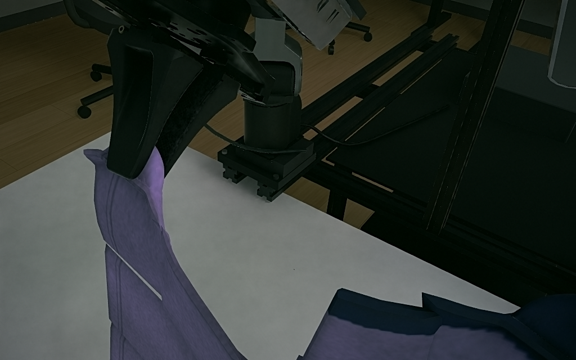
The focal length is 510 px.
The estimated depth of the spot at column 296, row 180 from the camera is 86 cm.
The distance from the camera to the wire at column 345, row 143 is 93 cm.
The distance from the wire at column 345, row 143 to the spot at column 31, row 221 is 53 cm.
